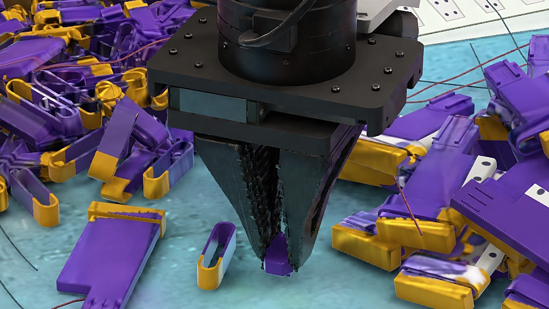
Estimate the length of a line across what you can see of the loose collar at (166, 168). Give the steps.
True size ≈ 1.5 cm
Endpoints: (157, 159), (178, 180)
Apparent size = sqrt((178 - 157)^2 + (180 - 159)^2) = 30 px
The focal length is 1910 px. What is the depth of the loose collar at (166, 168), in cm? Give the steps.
Depth = focal length * true size / apparent size = 1910 * 1.5 / 30 = 95.5 cm
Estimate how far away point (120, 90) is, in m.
0.922
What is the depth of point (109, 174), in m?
0.888
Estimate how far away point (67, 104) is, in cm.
92.0
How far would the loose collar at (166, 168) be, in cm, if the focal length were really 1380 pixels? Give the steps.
Depth = focal length * true size / apparent size = 1380 * 1.5 / 30 = 69.0 cm
